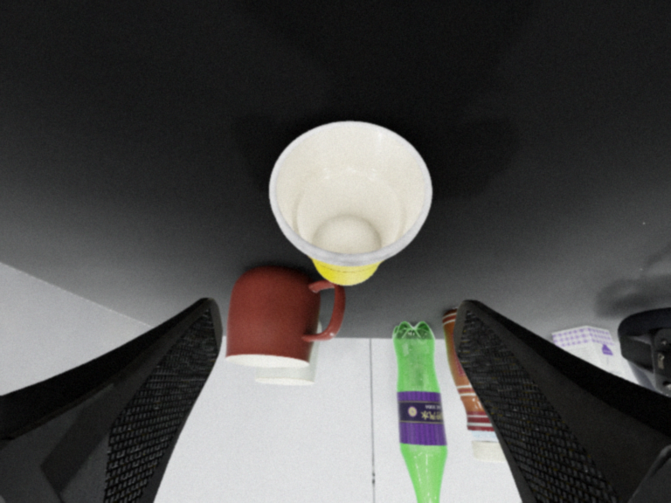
Query: What is the lateral distance, with direction, from the gripper tips to the spot at (632, 242)? Use a full sentence.
Result: For the fingers to line up with the spot at (632, 242), the hand should shift 23.5 centimetres right.
Query: Is the gripper going to be short of the red mug near (262, 312) even after moving 30 centimetres in the direction it points?
Result: Nope
Query: Which side would I find the green soda bottle near (417, 363) on relative to my fingers, left or right? Use a full sentence.
Result: To center on the green soda bottle near (417, 363), the arm must translate right.
Query: Please say whether the red mug near (262, 312) lies to the right of the robot's hand.
Result: Nope
Query: The paper cup near (312, 191), left of the hand or right of it? Use a full sentence.
Result: In the photo, the paper cup near (312, 191) is found to the left of the gripper.
Query: How far do I shift left or right to line up with the spot at (548, 24)? Use a full sentence.
Result: Seen from the wrist camera, the spot at (548, 24) is offset from the fingertips by 7.7 centimetres right.
Query: Estimate how much forward motion is left before the fingertips draw even with the paper cup near (312, 191). Use a full sentence.
Result: Only counting the approach direction, the paper cup near (312, 191) is forward of the fingertip plane by 7.9 centimetres.
